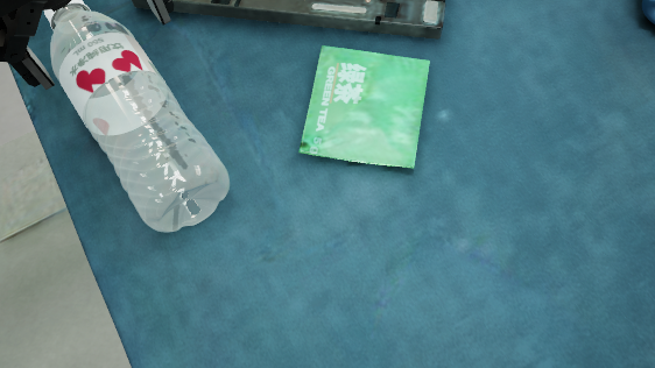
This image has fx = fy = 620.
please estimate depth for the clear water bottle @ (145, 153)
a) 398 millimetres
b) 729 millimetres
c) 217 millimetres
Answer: a
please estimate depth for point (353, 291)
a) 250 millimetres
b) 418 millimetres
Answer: b
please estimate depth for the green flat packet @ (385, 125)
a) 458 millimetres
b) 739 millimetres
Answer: a
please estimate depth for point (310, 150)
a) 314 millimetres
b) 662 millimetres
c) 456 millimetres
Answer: c
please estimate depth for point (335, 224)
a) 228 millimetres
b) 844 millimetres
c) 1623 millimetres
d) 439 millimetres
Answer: d
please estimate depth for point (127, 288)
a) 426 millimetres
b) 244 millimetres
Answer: a
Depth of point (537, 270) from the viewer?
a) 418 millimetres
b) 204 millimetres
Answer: a
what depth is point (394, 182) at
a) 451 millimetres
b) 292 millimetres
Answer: a
